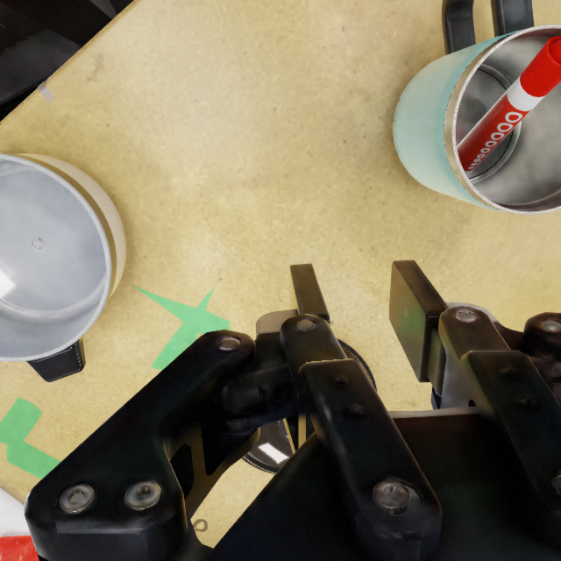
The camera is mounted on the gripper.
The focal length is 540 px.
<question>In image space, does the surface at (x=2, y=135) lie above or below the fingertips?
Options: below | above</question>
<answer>above</answer>
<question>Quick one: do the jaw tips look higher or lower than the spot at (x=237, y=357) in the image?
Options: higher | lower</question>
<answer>higher</answer>
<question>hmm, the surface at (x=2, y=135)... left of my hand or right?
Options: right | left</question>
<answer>left</answer>
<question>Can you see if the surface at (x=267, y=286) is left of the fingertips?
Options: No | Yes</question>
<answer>Yes</answer>
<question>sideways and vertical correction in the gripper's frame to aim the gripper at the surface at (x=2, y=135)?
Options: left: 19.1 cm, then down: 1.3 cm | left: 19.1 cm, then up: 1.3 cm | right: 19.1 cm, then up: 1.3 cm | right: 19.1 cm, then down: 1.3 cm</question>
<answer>left: 19.1 cm, then up: 1.3 cm</answer>
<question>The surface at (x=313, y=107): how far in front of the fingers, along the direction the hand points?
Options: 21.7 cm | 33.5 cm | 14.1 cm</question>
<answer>21.7 cm</answer>
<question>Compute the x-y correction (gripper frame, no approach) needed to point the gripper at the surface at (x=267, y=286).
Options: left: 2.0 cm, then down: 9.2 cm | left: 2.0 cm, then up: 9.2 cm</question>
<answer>left: 2.0 cm, then down: 9.2 cm</answer>
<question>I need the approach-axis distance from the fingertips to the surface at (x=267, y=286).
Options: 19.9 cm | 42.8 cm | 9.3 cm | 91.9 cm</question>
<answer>19.9 cm</answer>
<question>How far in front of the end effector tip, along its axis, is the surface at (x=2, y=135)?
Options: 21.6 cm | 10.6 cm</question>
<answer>21.6 cm</answer>
